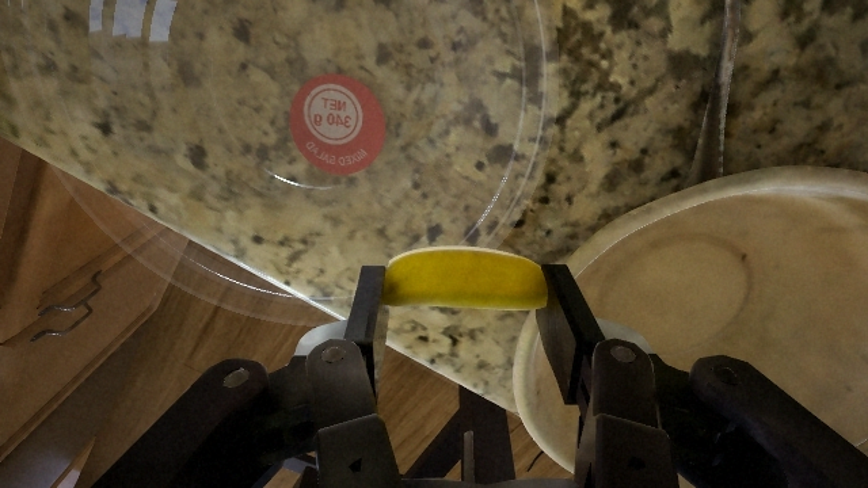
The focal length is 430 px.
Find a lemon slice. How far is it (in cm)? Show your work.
Location: (446, 278)
Opposite edges: (385, 274), (545, 280)
Size in pixels = √((545 − 385)² + (280 − 274)²) = 160 px
Actual size ≈ 4.8 cm
Distance = focal length × actual size / size in pixels = 430 × 4.8 / 160 = 12.9 cm
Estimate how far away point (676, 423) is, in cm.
9.0
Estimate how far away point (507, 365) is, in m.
0.292
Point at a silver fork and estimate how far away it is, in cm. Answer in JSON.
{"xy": [715, 121], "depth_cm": 21.0}
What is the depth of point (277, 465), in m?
0.096
